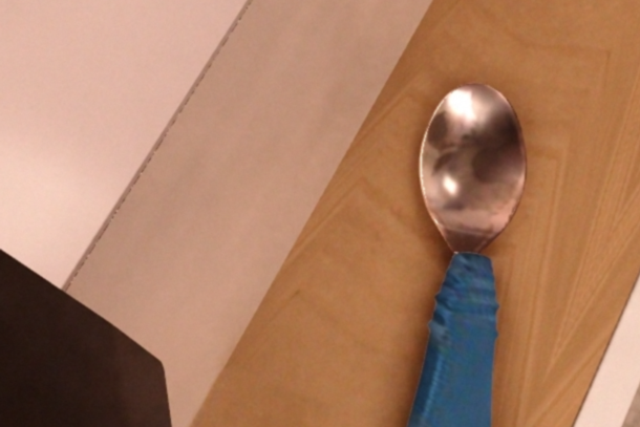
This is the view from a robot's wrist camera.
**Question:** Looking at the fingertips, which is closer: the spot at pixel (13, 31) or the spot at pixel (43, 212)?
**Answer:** spot at pixel (43, 212)

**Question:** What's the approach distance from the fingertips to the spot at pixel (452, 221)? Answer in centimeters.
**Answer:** 13.7

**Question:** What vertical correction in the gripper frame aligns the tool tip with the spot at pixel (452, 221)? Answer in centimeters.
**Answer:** down: 2.6

